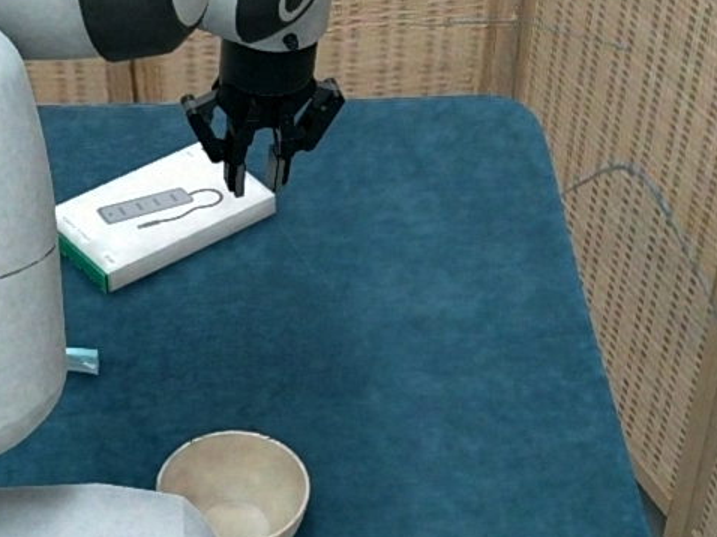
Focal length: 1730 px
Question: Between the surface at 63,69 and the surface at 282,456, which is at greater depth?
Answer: The surface at 63,69, I'd say.

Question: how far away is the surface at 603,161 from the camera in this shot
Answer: I'd say 2.18 meters.

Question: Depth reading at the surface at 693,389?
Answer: Around 2.13 meters.

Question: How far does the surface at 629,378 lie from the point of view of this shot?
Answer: The depth is 2.27 meters.

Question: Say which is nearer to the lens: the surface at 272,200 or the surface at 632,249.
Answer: The surface at 272,200 is closest.

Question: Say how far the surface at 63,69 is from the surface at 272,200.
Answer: About 0.62 meters, straight-line.

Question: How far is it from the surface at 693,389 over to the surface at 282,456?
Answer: Somewhere around 0.91 meters.

